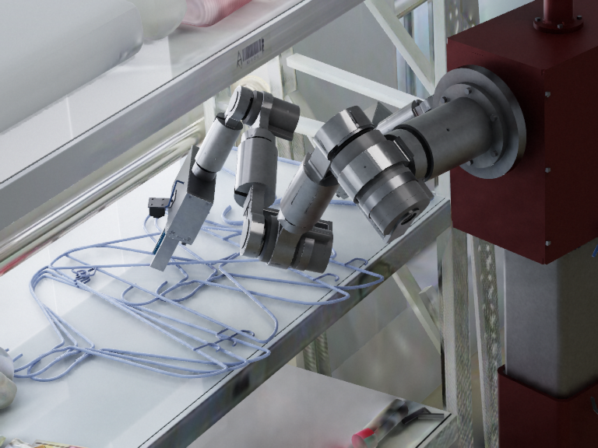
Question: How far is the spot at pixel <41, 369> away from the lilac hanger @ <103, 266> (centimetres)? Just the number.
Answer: 30

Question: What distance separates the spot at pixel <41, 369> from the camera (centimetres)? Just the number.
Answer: 281

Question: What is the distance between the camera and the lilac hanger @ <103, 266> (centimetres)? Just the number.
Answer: 306

